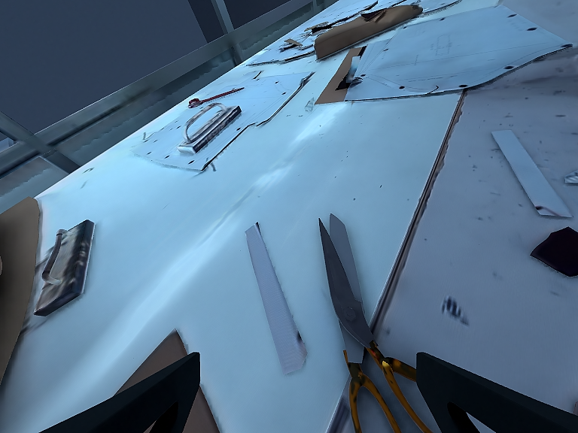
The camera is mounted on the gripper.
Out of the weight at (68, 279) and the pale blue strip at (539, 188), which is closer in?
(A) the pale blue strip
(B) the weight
A
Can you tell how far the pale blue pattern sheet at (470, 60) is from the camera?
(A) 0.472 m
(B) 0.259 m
A
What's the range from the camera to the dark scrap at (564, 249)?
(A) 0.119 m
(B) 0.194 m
B
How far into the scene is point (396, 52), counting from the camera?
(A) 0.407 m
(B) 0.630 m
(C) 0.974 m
B
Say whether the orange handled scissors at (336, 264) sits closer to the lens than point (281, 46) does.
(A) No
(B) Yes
B
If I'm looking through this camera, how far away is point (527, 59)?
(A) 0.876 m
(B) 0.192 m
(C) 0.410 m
C
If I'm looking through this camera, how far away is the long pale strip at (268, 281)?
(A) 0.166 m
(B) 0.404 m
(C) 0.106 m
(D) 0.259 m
D
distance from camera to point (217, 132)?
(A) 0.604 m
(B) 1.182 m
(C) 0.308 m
A
